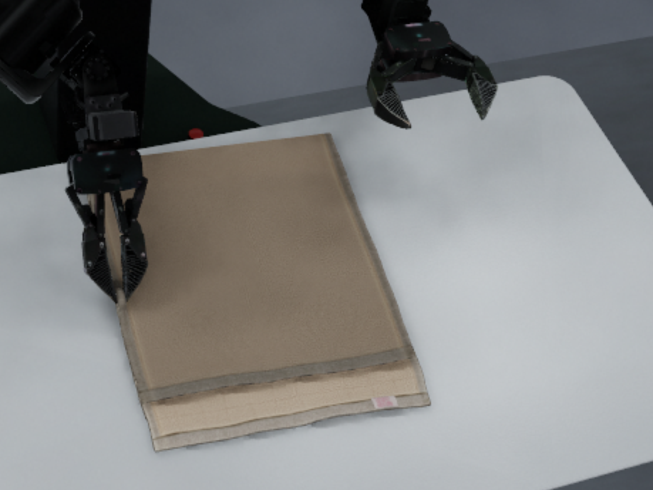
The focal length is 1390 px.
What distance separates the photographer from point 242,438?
5.029ft

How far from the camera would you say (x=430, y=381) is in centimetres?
162.1

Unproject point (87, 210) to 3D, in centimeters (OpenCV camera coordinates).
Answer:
(-27.5, -4.0, 158.6)

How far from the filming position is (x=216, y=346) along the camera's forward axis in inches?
62.75

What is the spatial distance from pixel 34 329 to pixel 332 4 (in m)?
1.79

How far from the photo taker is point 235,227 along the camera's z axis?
5.615 ft

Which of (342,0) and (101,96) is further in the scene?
(342,0)

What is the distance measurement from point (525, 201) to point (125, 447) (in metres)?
0.64

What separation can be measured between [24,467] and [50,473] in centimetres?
2.8

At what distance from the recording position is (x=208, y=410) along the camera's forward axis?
1.54m

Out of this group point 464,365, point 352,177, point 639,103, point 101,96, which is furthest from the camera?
point 639,103

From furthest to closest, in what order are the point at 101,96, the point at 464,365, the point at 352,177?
the point at 352,177 > the point at 464,365 > the point at 101,96

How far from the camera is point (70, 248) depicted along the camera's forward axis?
166.2cm

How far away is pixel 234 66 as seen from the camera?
3032 mm

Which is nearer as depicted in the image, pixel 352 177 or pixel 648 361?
pixel 648 361

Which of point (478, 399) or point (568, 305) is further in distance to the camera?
point (568, 305)

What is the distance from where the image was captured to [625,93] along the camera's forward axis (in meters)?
3.18

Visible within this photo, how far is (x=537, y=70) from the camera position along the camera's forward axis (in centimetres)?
318.0

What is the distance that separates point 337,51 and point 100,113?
65.83 inches

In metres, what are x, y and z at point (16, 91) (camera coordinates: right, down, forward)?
(-0.348, -0.172, 1.543)

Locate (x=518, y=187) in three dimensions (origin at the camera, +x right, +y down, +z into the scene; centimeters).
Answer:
(25.1, -7.6, 183.9)

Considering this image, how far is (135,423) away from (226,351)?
0.14 meters

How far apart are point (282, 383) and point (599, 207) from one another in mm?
524
